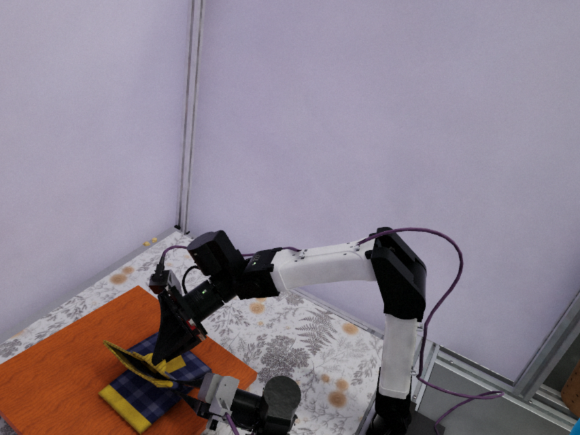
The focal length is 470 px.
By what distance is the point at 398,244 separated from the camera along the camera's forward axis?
2.480 ft

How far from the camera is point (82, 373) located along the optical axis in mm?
867

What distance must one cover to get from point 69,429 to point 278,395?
0.369m

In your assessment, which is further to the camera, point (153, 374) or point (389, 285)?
point (153, 374)

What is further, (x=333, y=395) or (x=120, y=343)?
(x=333, y=395)

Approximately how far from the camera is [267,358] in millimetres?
1068

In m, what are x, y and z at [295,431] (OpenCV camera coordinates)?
(0.011, 0.424, 0.930)

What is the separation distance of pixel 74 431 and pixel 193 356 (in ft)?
0.788

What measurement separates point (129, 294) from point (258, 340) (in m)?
0.315

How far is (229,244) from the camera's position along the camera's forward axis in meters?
0.836

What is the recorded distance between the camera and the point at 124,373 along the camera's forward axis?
2.864 ft

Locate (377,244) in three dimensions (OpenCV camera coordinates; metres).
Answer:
(0.139, 0.043, 0.748)

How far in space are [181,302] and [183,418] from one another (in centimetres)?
20.9

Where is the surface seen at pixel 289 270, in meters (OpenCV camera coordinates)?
(-0.001, 0.090, 0.784)

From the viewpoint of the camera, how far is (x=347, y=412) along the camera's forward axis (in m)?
0.987

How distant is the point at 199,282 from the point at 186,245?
164 millimetres

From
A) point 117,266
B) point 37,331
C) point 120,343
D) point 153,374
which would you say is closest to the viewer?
point 153,374

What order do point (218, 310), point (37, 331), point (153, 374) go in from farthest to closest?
point (218, 310)
point (37, 331)
point (153, 374)

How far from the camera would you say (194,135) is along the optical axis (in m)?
1.299

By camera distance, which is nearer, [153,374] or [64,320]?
[153,374]

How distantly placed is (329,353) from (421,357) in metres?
0.353

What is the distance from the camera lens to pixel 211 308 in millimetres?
835

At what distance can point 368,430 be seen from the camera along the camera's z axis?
946 mm
